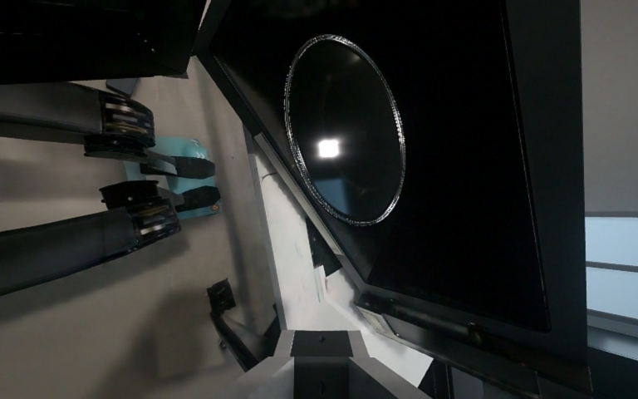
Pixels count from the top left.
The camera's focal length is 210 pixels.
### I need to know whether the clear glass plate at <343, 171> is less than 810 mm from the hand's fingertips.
yes

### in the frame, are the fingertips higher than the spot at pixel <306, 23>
no

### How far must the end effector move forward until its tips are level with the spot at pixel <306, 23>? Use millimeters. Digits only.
247

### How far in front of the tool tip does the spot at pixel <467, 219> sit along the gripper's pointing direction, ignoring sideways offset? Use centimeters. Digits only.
32.6

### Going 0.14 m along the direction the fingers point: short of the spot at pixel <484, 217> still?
yes

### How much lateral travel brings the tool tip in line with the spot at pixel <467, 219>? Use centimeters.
right: 28.5

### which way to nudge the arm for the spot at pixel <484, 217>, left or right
right

